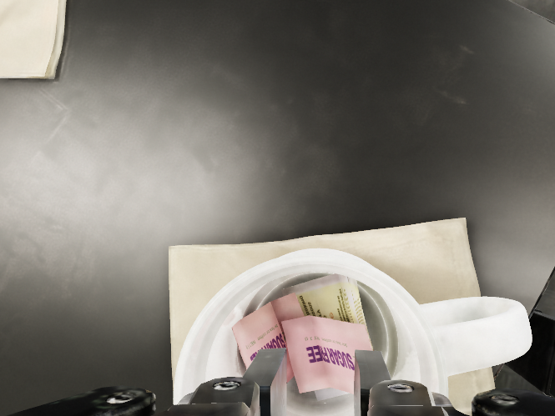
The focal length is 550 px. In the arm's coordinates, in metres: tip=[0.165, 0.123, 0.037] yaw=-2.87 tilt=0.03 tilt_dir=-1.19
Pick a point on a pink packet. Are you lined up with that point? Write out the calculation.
Pink packet: at (312, 367)
Going straight down, the gripper lands at: (326, 326)
Gap right in the image ≈ -0.007 m
Gap up in the image ≈ -0.021 m
Image right, in the arm's axes = (cos(yaw), sin(yaw)) = (cos(-2.87), sin(-2.87)) = (-0.963, -0.268)
Image up, in the arm's axes = (-sin(yaw), cos(yaw)) = (0.268, -0.963)
Move = gap right × image right + gap up × image up = -0.007 × (-0.963, -0.268) + (-0.021) × (0.268, -0.963) = (0.001, 0.022) m
Target = tip + move = (0.165, 0.123) + (0.001, 0.022) = (0.166, 0.145) m
Length of the move = √(0.001² + 0.022²) = 0.022 m
Lined up (within 0.02 m)? 0.022 ≥ 0.02, so no
